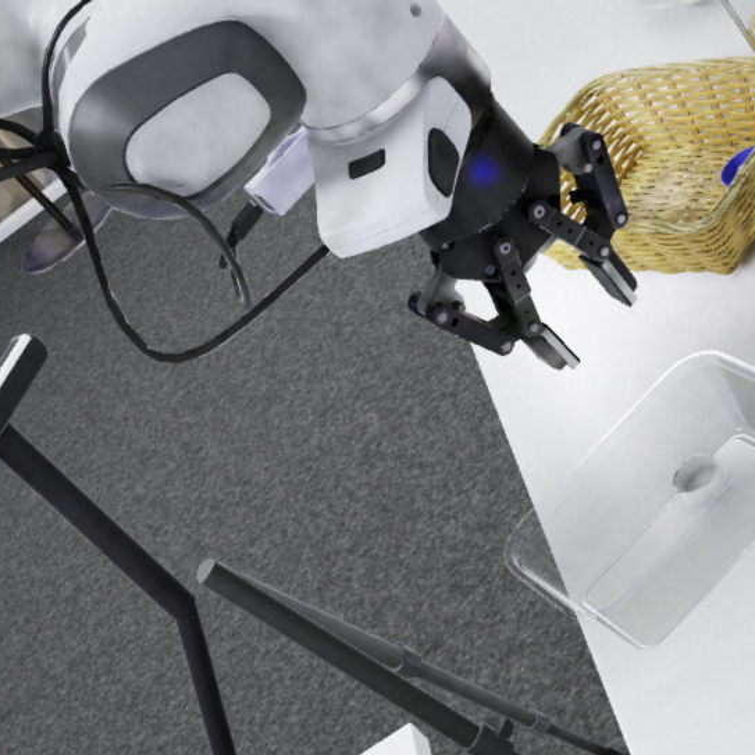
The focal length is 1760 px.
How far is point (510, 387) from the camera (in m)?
1.228
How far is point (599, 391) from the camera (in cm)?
115.8
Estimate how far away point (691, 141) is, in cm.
130.3
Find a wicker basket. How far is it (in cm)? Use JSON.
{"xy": [651, 241], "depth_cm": 115.7}
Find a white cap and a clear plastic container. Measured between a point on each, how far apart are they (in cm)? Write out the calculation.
White cap: pixel (695, 472), depth ≈ 103.2 cm
Clear plastic container: pixel (609, 505), depth ≈ 102.9 cm
Offset in the image plane ≈ 5.4 cm
Depth offset = 103.2 − 102.9 = 0.3 cm
Total distance = √(offset in the image plane² + depth offset²) = √(5.4² + 0.3²) = 5.4 cm
